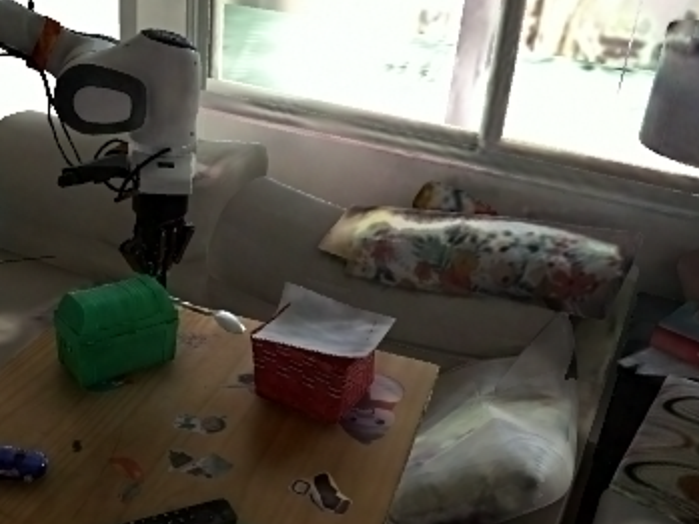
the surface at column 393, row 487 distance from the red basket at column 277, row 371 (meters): 0.189
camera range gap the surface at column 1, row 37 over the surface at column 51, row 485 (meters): 0.197
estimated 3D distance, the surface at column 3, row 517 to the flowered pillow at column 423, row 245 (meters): 1.456
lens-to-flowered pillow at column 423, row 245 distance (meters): 2.156
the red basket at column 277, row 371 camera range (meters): 1.025
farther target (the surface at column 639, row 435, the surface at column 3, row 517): surface at column 639, row 435
